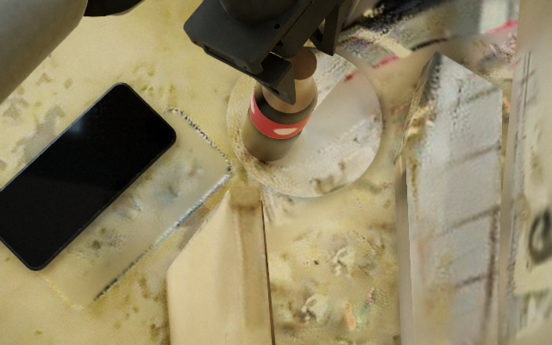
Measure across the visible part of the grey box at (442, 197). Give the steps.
Physical size ≈ 9.5 cm
Opposite edges: (395, 197), (501, 199)
Size in the image = √((501 − 395)² + (199 − 197)²) = 106 px
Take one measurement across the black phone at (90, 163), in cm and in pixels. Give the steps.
Physical size ≈ 17.9 cm
Opposite edges: (5, 245), (150, 106)
Size in the image = √((150 − 5)² + (245 − 106)²) = 201 px
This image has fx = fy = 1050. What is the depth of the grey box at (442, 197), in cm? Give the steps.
Distance = focal length × physical size ÷ size in the image = 1050 × 9.5 ÷ 106 = 94.1 cm
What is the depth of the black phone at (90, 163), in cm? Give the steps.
Distance = focal length × physical size ÷ size in the image = 1050 × 17.9 ÷ 201 = 93.5 cm
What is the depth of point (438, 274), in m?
0.91
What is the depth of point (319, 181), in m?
0.96
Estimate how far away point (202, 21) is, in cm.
68.0
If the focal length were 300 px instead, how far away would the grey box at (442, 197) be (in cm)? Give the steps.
Distance = focal length × physical size ÷ size in the image = 300 × 9.5 ÷ 106 = 26.9 cm
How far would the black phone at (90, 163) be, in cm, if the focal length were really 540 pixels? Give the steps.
Distance = focal length × physical size ÷ size in the image = 540 × 17.9 ÷ 201 = 48.1 cm
